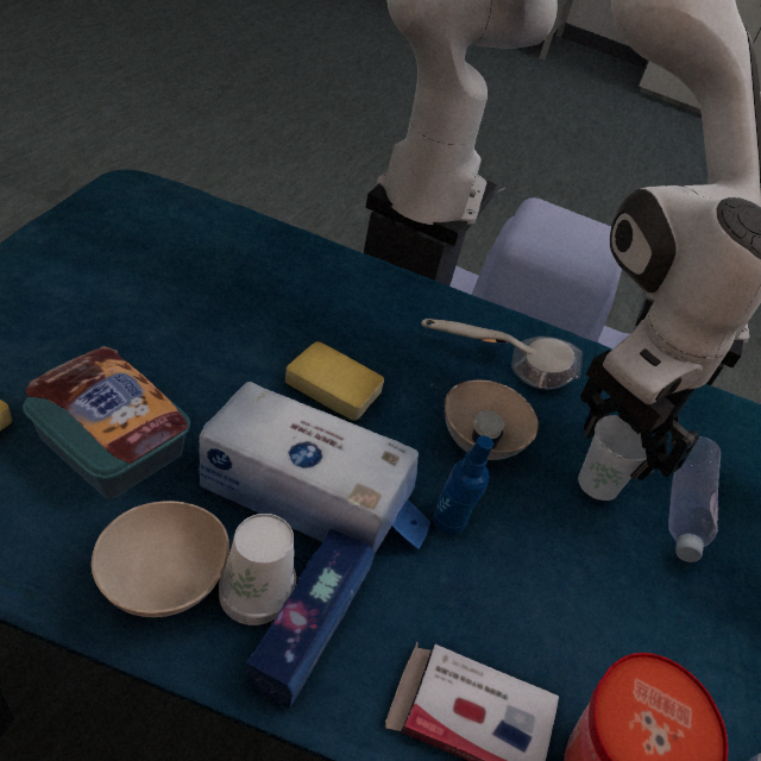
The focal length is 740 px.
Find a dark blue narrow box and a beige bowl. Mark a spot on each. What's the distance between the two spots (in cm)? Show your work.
Dark blue narrow box: pixel (281, 661), depth ≈ 65.1 cm
Beige bowl: pixel (180, 555), depth ≈ 73.5 cm
Gap in the image plane ≈ 14.1 cm
Depth gap = 73.5 − 65.1 = 8.4 cm
Total distance = √(gap in the image plane² + depth gap²) = √(14.1² + 8.4²) = 16.4 cm
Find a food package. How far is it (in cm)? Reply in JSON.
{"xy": [121, 390], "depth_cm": 75.9}
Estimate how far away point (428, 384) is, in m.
1.000
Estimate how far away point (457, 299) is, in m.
1.147
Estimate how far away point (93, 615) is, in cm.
68.4
